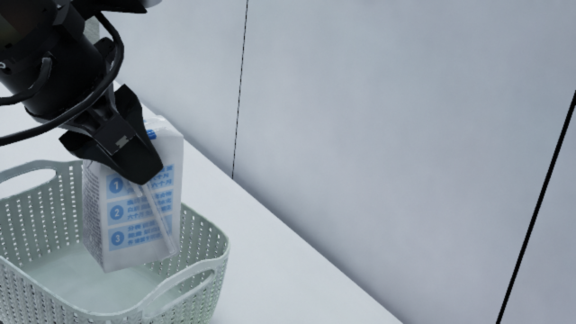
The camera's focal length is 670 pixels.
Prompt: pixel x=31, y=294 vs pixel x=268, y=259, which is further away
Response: pixel x=268, y=259

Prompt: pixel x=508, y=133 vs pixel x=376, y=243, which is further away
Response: pixel x=376, y=243

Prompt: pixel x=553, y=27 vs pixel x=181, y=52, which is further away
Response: pixel x=181, y=52

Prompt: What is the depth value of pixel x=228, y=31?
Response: approximately 784 mm

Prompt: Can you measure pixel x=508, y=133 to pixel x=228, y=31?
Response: approximately 397 mm

